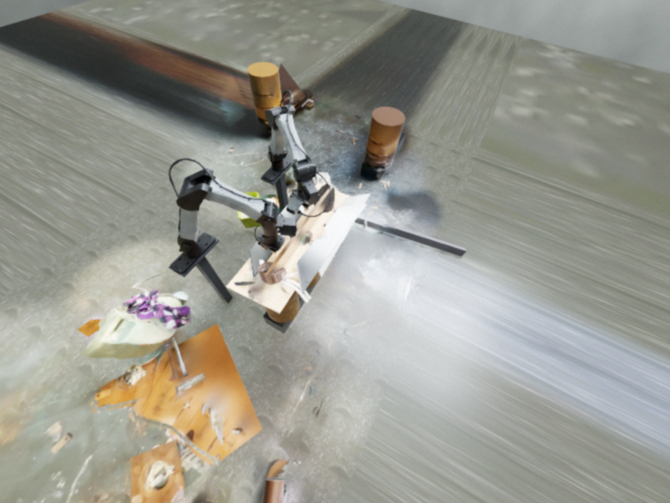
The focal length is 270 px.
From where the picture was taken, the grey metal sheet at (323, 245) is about 1.16 m away.
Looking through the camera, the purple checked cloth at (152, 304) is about 1.31 m away.
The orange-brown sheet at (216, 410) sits 1.27 m from the camera.
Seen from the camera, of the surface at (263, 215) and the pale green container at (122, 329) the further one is the pale green container at (122, 329).
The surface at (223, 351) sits 1.41 m from the camera.
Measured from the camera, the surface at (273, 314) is 1.30 m away.
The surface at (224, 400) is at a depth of 1.30 m.
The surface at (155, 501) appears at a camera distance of 1.09 m.
